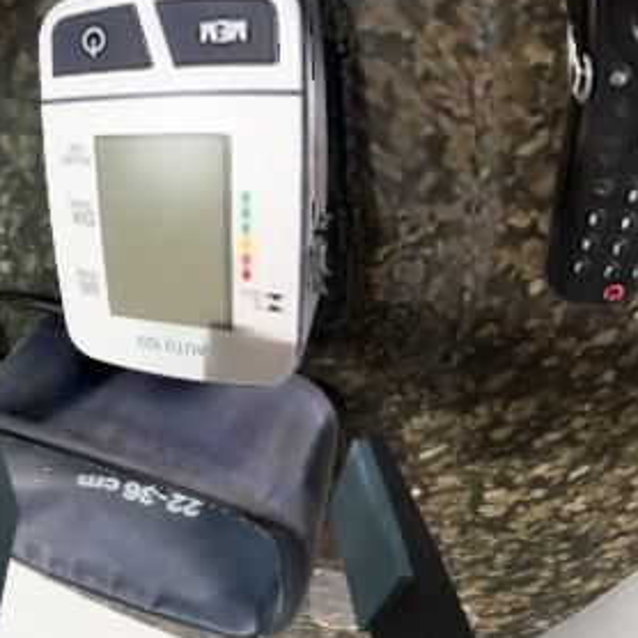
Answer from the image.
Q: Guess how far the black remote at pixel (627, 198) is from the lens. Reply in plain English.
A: The black remote at pixel (627, 198) is at a depth of 0.144 m.
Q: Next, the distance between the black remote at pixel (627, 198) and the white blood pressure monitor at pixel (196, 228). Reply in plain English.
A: A string stretched from the black remote at pixel (627, 198) to the white blood pressure monitor at pixel (196, 228) would measure 0.136 m.
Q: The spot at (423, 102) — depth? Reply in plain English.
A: In this image, the depth of the spot at (423, 102) is roughly 0.165 m.
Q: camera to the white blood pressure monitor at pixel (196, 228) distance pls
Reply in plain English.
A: From the look of it, the white blood pressure monitor at pixel (196, 228) is 0.154 m from the camera.
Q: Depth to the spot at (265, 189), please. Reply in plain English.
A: The camera depth at the spot at (265, 189) is 0.147 m.
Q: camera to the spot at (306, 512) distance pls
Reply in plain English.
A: The camera depth at the spot at (306, 512) is 0.190 m.
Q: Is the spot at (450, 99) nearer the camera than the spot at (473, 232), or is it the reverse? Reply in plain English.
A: Of the spot at (450, 99) and the spot at (473, 232), the camera is closer to the spot at (450, 99).
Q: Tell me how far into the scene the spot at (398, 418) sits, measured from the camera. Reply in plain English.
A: The spot at (398, 418) appears at a camera distance of 0.247 m.
